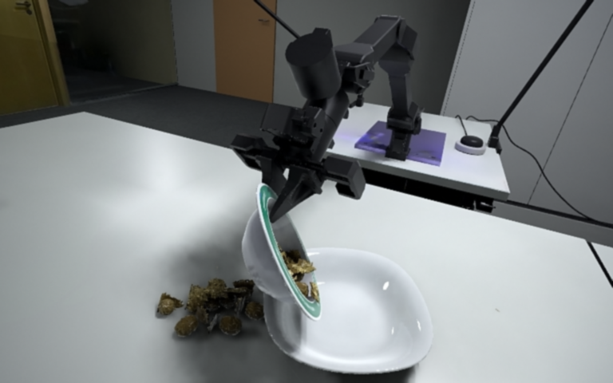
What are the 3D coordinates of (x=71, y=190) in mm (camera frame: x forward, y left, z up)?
(694, 490, 2)

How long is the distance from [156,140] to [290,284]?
2.763ft

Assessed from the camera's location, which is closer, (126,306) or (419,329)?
(419,329)

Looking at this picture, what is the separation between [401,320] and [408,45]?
0.483 m

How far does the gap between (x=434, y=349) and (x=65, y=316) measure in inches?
18.38

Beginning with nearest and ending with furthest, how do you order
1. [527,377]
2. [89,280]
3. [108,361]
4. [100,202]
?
[108,361] < [527,377] < [89,280] < [100,202]

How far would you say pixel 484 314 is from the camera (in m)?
0.482

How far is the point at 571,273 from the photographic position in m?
0.587

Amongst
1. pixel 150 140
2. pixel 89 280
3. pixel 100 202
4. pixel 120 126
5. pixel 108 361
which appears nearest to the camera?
pixel 108 361

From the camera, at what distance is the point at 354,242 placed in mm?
615

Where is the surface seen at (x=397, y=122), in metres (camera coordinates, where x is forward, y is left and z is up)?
(0.896, -0.243, 0.186)

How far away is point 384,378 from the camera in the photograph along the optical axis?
1.251 ft

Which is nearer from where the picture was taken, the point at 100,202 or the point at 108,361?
the point at 108,361

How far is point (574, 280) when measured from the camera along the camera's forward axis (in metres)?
0.570

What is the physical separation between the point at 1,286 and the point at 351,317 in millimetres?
477

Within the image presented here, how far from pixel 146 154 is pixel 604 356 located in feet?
3.245

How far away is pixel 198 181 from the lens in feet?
2.553

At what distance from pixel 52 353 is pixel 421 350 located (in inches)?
16.33

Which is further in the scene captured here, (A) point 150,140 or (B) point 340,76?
(A) point 150,140

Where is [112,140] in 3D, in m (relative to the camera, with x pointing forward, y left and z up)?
(0.965, 0.560, 0.149)

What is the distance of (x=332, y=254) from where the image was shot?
1.700ft

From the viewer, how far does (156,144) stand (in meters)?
0.960

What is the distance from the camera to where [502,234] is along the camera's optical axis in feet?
2.246
